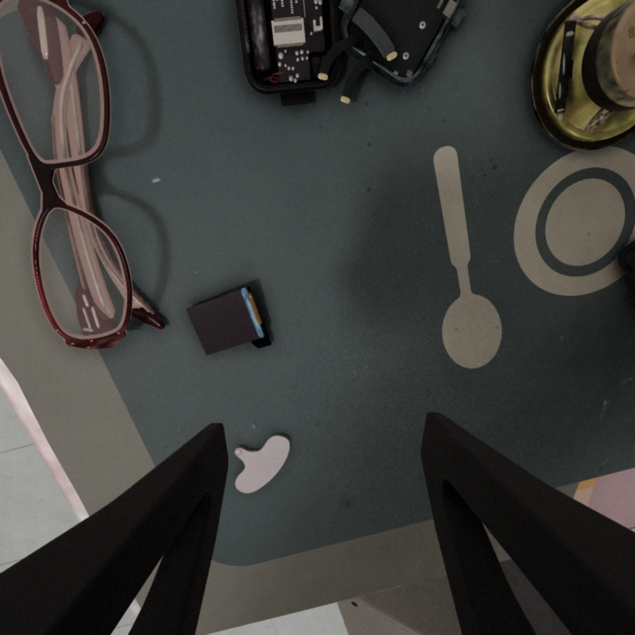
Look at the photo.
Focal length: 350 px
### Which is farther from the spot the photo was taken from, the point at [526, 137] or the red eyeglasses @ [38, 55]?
The point at [526, 137].

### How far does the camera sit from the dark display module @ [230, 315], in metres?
About 0.164 metres.

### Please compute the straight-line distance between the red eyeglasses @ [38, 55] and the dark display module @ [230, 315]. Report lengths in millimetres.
About 116 millimetres.

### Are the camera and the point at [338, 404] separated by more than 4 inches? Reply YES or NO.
YES.

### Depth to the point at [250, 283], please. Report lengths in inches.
About 6.6 inches.

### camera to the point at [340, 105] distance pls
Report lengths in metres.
About 0.147 metres.

